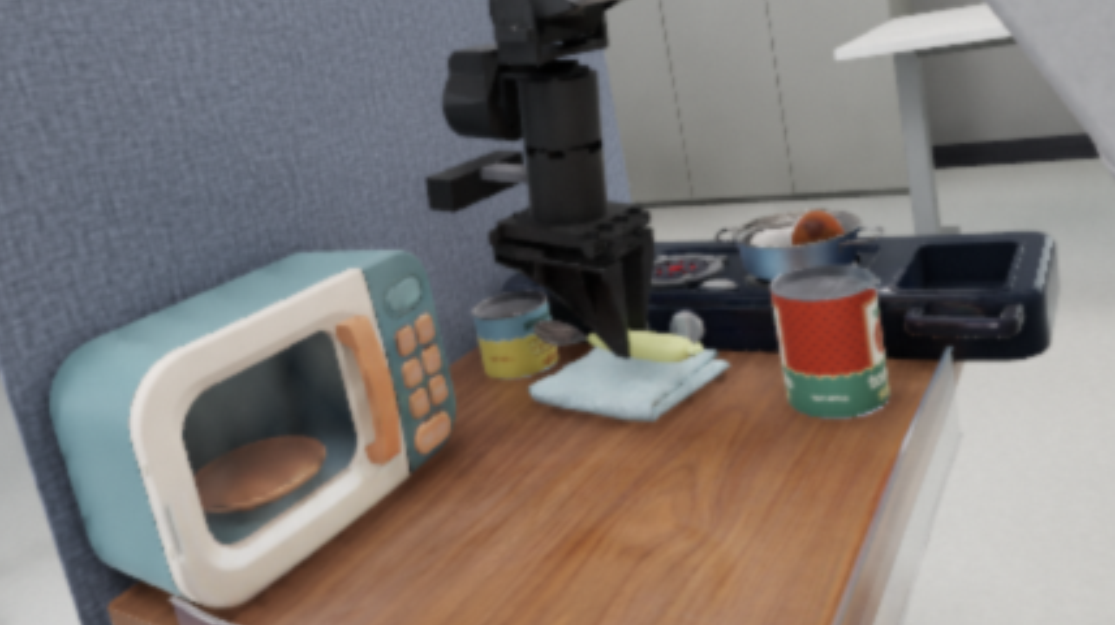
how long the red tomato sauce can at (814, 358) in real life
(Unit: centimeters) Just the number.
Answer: 10.4
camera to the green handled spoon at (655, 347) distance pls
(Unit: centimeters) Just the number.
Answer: 62.9
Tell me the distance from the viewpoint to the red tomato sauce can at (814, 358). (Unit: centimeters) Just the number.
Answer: 56.9
